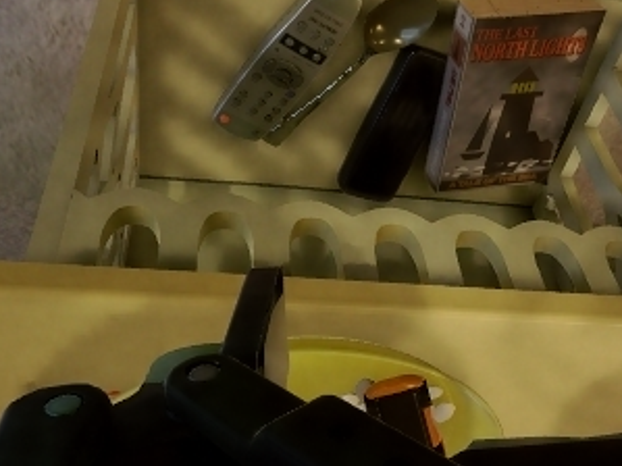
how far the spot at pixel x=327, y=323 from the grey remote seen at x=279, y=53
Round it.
about 13 inches
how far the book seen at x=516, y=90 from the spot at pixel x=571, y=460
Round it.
about 21 inches
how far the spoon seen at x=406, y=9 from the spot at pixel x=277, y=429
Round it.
about 20 inches
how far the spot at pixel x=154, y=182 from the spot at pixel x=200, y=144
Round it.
about 2 inches
